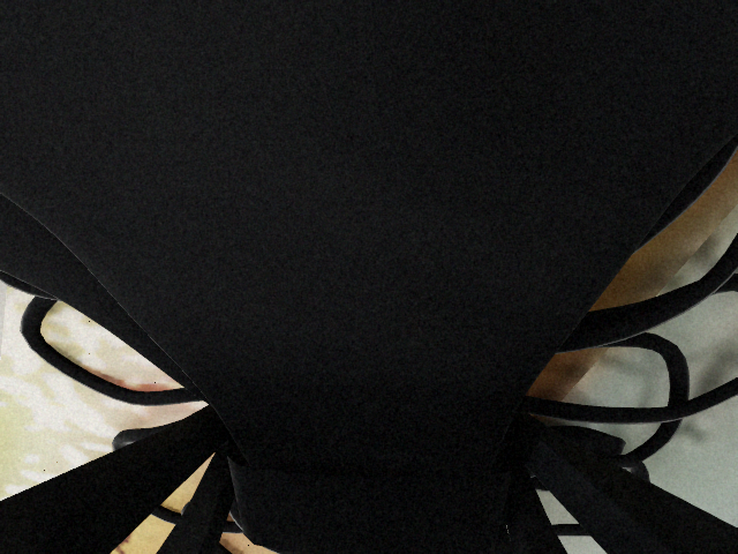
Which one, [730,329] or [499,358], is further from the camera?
[730,329]

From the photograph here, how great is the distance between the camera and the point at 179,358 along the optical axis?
0.07 metres

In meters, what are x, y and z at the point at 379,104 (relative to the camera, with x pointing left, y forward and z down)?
(-0.002, 0.051, -0.026)

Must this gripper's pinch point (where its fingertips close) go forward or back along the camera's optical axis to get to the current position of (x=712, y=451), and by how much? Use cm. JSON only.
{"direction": "forward", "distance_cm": 2.7}

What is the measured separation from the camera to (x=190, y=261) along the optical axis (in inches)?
2.39

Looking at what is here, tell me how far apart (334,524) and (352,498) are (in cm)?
1.1

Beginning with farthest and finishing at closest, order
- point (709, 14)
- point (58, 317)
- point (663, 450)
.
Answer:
point (663, 450)
point (58, 317)
point (709, 14)

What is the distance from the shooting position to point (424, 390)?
7.0 centimetres

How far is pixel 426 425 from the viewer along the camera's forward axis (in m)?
0.07

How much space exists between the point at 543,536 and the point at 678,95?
9.7cm

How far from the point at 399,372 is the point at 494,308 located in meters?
0.02

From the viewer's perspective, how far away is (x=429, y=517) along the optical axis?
8.2 centimetres

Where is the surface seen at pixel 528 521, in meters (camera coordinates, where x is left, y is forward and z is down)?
(-0.040, 0.084, 0.062)

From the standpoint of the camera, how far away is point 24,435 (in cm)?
12.8

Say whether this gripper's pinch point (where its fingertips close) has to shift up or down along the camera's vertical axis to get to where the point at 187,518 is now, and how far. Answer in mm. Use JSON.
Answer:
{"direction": "down", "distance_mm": 18}

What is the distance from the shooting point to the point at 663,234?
0.312 feet

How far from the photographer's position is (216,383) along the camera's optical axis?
71 mm

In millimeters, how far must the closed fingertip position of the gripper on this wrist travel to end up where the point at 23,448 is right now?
141

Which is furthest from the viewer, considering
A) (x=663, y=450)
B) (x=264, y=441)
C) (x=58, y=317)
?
(x=663, y=450)

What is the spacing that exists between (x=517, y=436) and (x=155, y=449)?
8.3 cm

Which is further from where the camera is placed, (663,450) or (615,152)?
(663,450)

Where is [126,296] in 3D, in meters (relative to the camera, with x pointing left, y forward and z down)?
(0.047, 0.064, 0.004)

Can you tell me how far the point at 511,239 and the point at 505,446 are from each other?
6.8 cm

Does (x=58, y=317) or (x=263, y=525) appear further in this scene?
(x=58, y=317)

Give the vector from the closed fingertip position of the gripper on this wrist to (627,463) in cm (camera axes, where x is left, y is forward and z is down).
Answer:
(-8.8, 0.3, 2.1)

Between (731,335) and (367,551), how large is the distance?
143 mm

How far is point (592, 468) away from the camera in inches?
2.50
